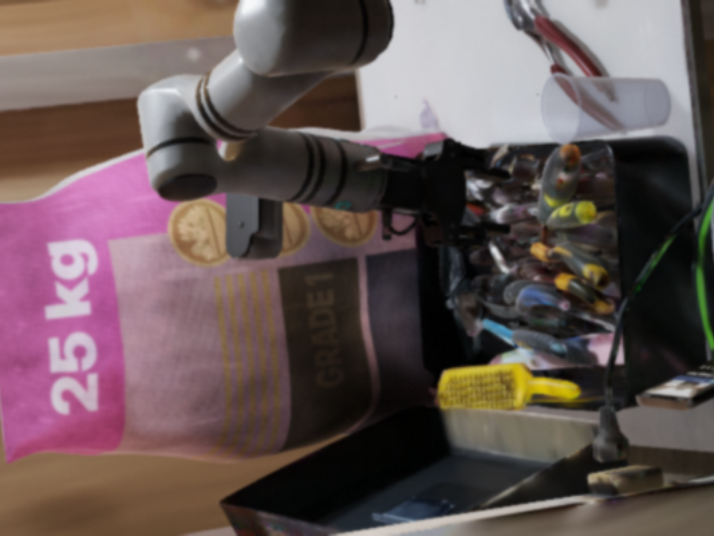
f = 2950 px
Input: Please tell me the depth of the yellow wire brush located at (511, 386) as seen from the camera. I need it in meters.
Output: 2.70
Input: Could you estimate how far the translucent plastic cup located at (569, 122) is from the camera? I need it in meters.
Output: 2.59
Input: Determine whether point (385, 422) is located at a distance greater than 2 meters from the camera.
Output: yes
Input: distance from camera to point (68, 208)? I need it in meters.
Output: 2.68
Input: From where this photo was taken, how far away is point (62, 330)? I need it in meters.
Output: 2.65
Input: Could you work out the distance between the yellow wire brush located at (511, 386) and point (425, 432)? I need it in meters.
Output: 0.16
Input: Not the pixel distance, the real one: how far is the translucent plastic cup located at (569, 122) from the small rectangular block located at (636, 476)? I need it in meters.
Output: 0.32
